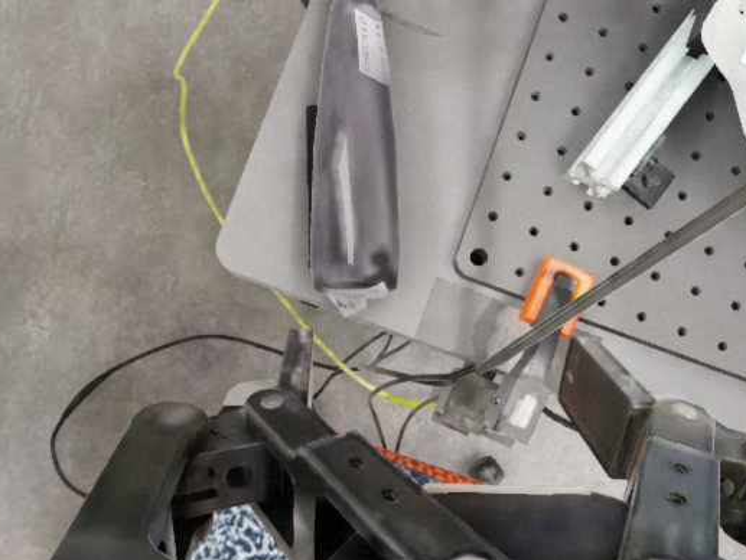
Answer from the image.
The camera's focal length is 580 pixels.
What's the horizontal offset of the dark grey tapered cylinder near (358, 119) from the tool tip in this view? Measure in centimeters. Tell me briefly. -> About 1.6 cm to the left, I think.
How far is the fingertip position from the spot at (559, 98)? Measure in centimeters. Tell me briefly. -> It's 24.4 cm.
Relative to the gripper, how far over to the left or right is the spot at (573, 0)? Measure in centimeters. Tell me briefly. -> 11.4 cm to the right to line up with the spot at (573, 0).
Looking at this frame, how far are the fingertips from the spot at (403, 324)? Measure in centimeters. Tell me briefly. -> I'd put it at 17.1 cm.
What advance is still needed to bring the fingertips level with the dark grey tapered cylinder near (358, 119)? Measure in centimeters. Tell me briefly. -> Around 17.2 cm to go.
Determine if the end effector, advanced 10 cm along its pointing direction, would still be short of the spot at (573, 0). -> yes
